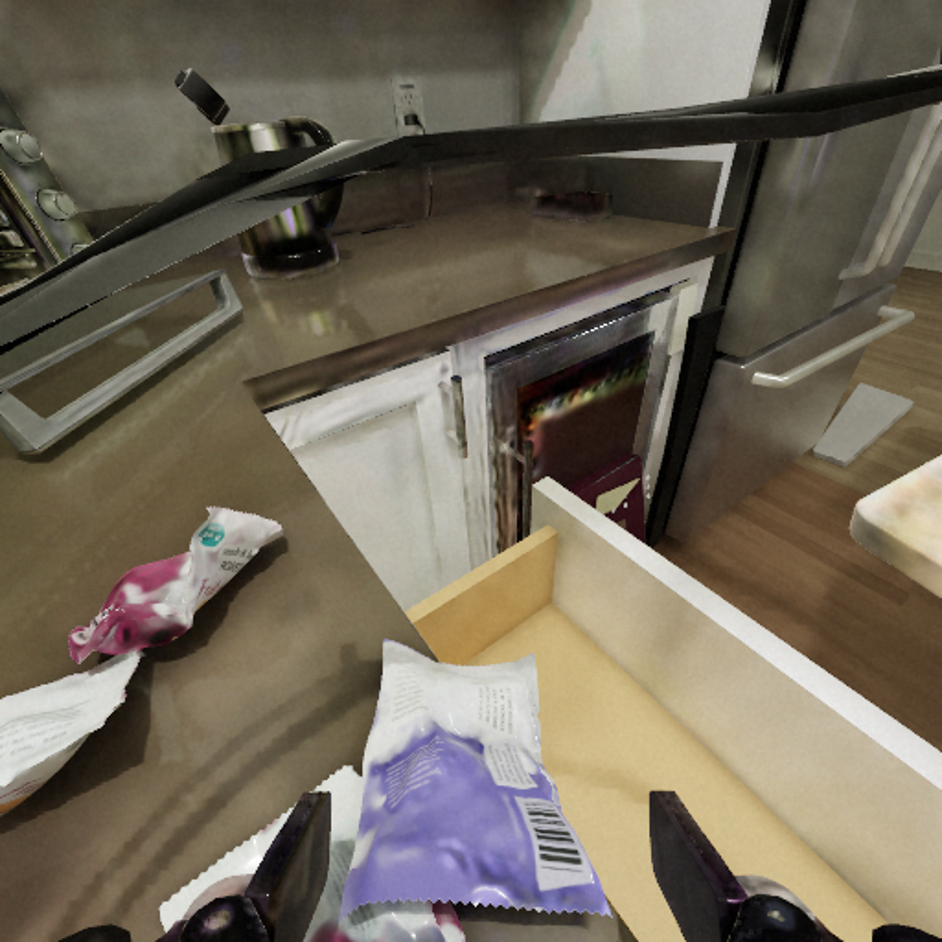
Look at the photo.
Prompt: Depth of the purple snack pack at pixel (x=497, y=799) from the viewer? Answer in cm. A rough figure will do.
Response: 15cm

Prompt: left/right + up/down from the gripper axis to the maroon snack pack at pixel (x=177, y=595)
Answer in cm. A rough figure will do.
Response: 15cm to the left, 4cm up

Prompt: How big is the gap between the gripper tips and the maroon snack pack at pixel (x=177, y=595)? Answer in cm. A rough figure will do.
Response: 18cm

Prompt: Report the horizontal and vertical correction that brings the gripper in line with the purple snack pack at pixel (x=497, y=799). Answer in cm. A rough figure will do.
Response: 0cm to the right, 1cm down

